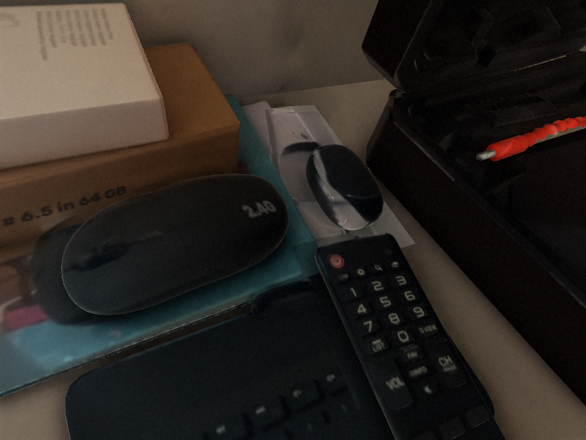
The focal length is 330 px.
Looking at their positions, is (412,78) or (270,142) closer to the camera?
(412,78)

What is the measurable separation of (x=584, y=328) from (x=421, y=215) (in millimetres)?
99

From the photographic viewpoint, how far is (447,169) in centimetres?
19.5

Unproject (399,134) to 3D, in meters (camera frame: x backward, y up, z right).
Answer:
(-0.213, 0.054, 0.068)

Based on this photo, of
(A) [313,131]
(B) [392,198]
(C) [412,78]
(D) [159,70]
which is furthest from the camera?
(A) [313,131]

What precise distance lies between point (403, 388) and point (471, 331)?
0.071 m

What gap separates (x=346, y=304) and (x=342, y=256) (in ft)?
0.086

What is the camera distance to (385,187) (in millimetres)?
241

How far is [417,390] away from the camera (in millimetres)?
143

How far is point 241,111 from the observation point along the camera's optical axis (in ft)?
0.800

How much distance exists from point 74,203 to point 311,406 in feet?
0.476

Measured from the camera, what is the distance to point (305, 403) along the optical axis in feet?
0.472

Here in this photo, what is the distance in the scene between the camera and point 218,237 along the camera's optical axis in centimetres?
14.7

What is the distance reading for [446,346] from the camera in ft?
0.511

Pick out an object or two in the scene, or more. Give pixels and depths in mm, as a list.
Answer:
- black computer mouse [201,230]: 146 mm
- black remote control [407,334]: 156 mm

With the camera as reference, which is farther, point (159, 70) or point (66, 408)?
point (159, 70)

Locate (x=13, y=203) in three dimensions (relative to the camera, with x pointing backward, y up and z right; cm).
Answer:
(-14.4, 0.7, -12.1)

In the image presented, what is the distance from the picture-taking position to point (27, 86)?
0.437 feet
